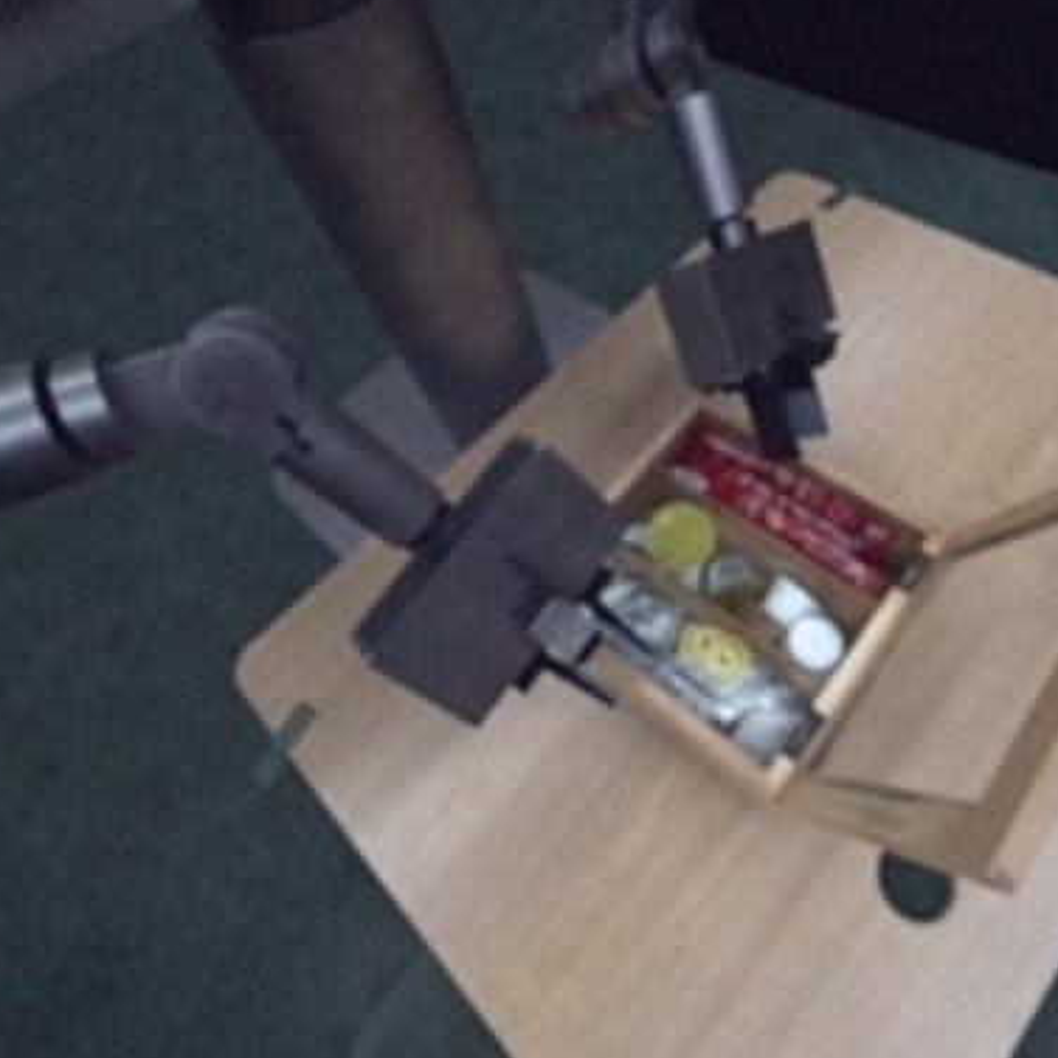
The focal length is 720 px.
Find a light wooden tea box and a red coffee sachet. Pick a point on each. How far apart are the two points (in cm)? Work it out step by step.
Light wooden tea box: pixel (1045, 603), depth ≈ 34.3 cm
Red coffee sachet: pixel (763, 507), depth ≈ 55.0 cm
Offset across the image ≈ 10.3 cm
Depth offset = 55.0 − 34.3 = 20.7 cm
Total distance = √(offset across the image² + depth offset²) = √(10.3² + 20.7²) = 23.1 cm
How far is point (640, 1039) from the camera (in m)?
0.451
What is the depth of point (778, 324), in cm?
51.1
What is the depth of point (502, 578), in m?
0.406
